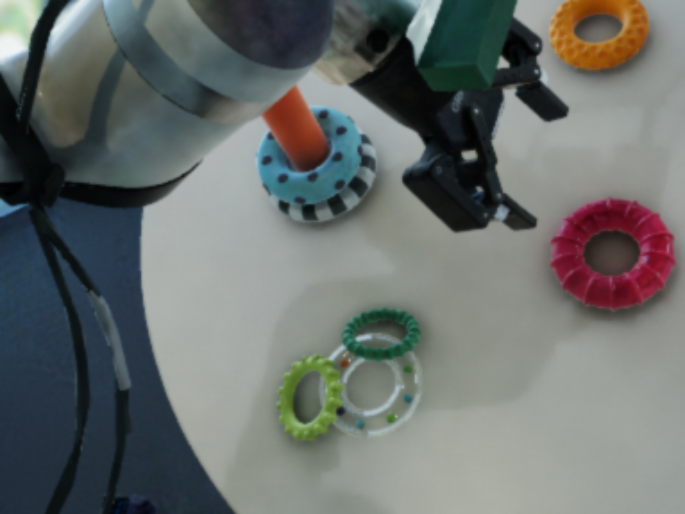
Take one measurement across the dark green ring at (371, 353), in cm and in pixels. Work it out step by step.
True size ~ 6.2 cm
Opposite edges: (342, 334), (420, 334)
Size in pixels = 420 - 342 = 78 px
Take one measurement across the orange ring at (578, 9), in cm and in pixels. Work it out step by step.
True size ~ 8.8 cm
Opposite edges: (549, 28), (649, 28)
Size in pixels = 649 - 549 = 100 px
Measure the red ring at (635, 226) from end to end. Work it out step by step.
True size ~ 9.3 cm
Opposite edges: (550, 254), (674, 254)
Size in pixels = 674 - 550 = 124 px
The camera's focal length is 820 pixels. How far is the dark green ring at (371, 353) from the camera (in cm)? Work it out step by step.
Depth = focal length * true size / size in pixels = 820 * 6.2 / 78 = 65.2 cm
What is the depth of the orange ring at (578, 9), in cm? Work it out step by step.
Depth = focal length * true size / size in pixels = 820 * 8.8 / 100 = 72.2 cm
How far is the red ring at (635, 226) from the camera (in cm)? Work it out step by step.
Depth = focal length * true size / size in pixels = 820 * 9.3 / 124 = 61.5 cm
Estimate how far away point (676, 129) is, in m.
0.697
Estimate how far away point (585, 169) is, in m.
0.701
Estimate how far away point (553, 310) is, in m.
0.649
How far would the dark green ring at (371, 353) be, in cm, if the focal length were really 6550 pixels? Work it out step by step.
Depth = focal length * true size / size in pixels = 6550 * 6.2 / 78 = 520.6 cm
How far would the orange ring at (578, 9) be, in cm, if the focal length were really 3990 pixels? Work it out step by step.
Depth = focal length * true size / size in pixels = 3990 * 8.8 / 100 = 351.1 cm
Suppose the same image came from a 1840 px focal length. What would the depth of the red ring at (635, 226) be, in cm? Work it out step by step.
Depth = focal length * true size / size in pixels = 1840 * 9.3 / 124 = 138.0 cm
